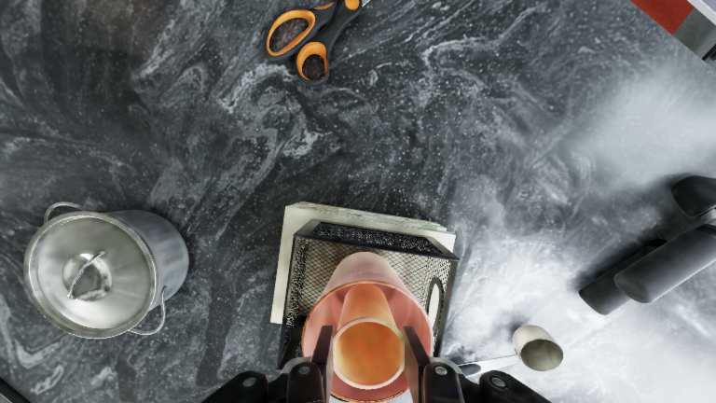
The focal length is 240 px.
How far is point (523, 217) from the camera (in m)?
0.27
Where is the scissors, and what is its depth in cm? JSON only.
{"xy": [327, 37], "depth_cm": 24.7}
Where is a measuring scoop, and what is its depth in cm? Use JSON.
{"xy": [551, 356], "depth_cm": 26.8}
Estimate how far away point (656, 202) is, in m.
0.27
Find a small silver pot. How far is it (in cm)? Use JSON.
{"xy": [175, 262], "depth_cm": 25.3}
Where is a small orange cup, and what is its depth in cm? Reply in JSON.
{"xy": [358, 345], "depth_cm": 15.7}
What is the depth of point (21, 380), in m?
0.30
